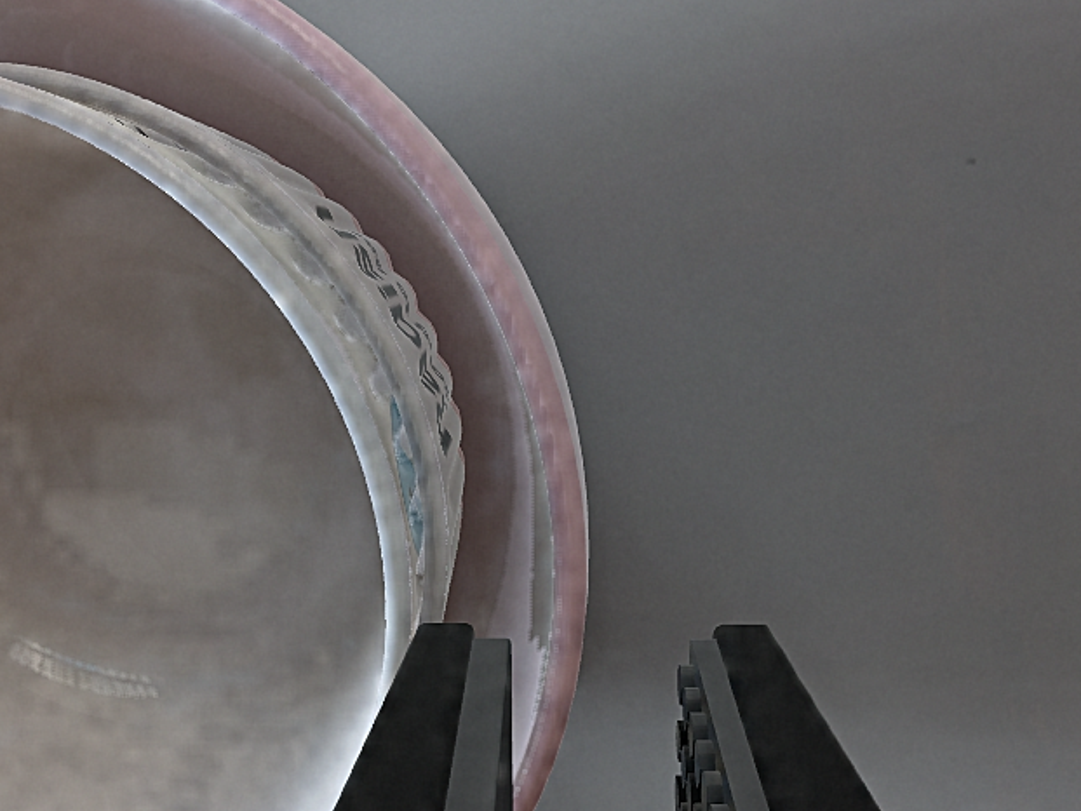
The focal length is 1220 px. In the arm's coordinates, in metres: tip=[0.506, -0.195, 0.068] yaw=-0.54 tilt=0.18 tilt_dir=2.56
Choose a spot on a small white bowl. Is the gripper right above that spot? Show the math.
Small white bowl: pixel (439, 453)
Where the gripper would land: (696, 419)
Offset right in the image ≈ -0.027 m
Offset up in the image ≈ 0.010 m (measured parallel to the ground, though from here the point appears below the landing spot)
Image right, in the arm's axes = (cos(yaw), sin(yaw)) = (cos(-0.54), sin(-0.54)) = (0.858, -0.514)
Image up, in the arm's axes = (-sin(yaw), cos(yaw)) = (0.514, 0.858)
Move = offset right × image right + offset up × image up = -0.027 × (0.858, -0.514) + 0.010 × (0.514, 0.858) = (-0.018, 0.022) m
New position = tip + move = (0.506, -0.195) + (-0.018, 0.022) = (0.488, -0.173) m
Length of the move = √((-0.018)² + 0.022²) = 0.028 m
Lined up (within 0.02 m)? 0.028 ≥ 0.02, so no
